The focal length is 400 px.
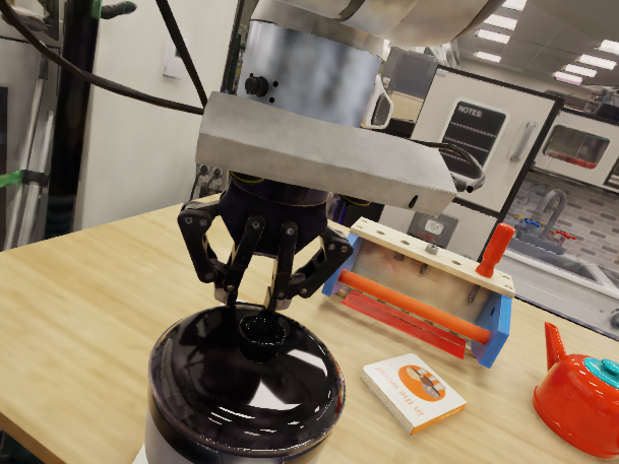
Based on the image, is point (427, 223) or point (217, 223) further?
point (427, 223)

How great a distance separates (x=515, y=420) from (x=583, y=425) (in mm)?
71

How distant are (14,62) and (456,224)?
110.3 cm

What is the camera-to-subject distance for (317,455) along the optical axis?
233 millimetres

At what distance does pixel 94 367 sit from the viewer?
1.265 ft

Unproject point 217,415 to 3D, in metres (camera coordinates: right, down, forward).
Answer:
(-0.048, 0.095, 0.204)

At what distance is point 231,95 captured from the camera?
0.654ft

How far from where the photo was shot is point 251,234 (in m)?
0.286

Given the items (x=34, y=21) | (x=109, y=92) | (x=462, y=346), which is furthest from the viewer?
(x=109, y=92)

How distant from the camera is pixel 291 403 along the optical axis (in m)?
0.221

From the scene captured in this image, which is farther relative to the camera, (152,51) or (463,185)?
(152,51)

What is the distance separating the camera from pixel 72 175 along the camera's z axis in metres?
0.810

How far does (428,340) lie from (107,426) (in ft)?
1.450

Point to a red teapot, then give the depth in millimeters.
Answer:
(596, 414), 460 millimeters

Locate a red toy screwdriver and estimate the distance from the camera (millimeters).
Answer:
(495, 256), 562 millimeters

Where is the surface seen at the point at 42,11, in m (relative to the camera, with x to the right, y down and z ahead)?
(-0.666, -0.549, 0.983)

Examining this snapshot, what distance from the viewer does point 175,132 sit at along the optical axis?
1.318 meters

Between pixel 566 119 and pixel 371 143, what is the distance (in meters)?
1.064

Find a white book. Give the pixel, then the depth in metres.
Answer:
(403, 392), 0.459 metres

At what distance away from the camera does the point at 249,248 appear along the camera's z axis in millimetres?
291
